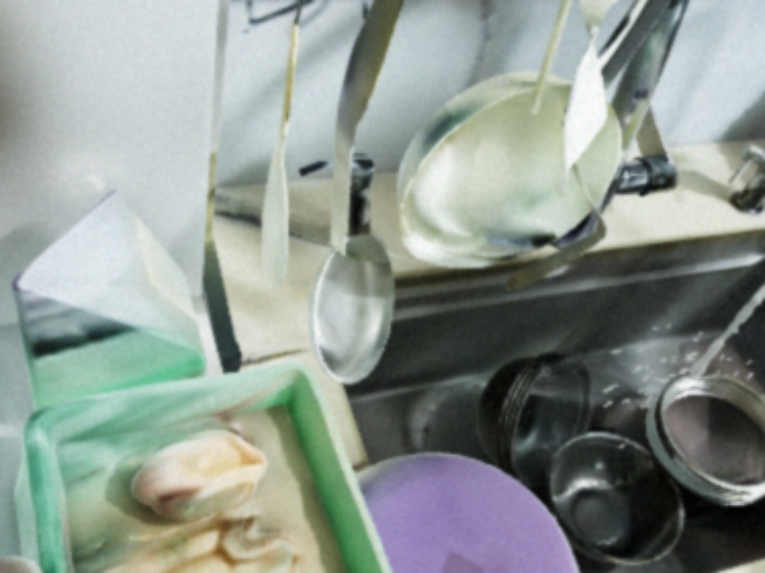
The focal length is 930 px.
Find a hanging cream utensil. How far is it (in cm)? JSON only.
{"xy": [273, 260], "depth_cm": 59.9}
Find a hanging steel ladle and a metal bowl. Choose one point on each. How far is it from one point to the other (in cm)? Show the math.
Hanging steel ladle: pixel (332, 314), depth ≈ 67.5 cm
Metal bowl: pixel (620, 486), depth ≈ 105.6 cm
Gap in the image plane ≈ 37.6 cm
Depth gap = 105.6 − 67.5 = 38.1 cm
Straight-line distance = √(gap in the image plane² + depth gap²) = √(37.6² + 38.1²) = 53.5 cm
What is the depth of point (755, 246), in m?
1.123
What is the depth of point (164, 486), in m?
0.464
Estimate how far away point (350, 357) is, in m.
0.686
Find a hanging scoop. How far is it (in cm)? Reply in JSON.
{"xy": [493, 144], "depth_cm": 64.5}
